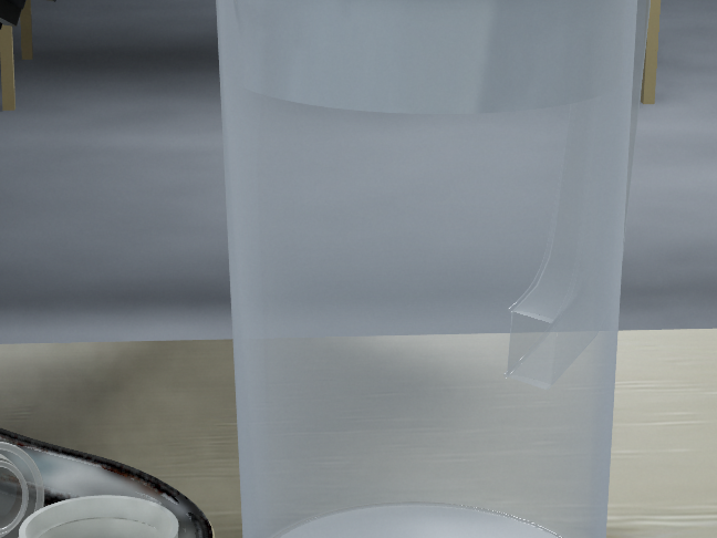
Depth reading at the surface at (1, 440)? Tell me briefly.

It's roughly 67.8 centimetres from the lens.

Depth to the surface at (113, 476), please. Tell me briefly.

65.2 centimetres or so.

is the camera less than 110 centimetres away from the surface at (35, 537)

yes

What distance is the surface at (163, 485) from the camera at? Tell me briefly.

Looks like 63.7 centimetres.

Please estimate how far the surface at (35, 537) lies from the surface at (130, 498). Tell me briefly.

About 3.5 centimetres apart.

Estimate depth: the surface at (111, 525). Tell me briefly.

Close to 62.1 centimetres.

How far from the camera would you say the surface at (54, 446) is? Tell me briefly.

It's 66.8 centimetres away.

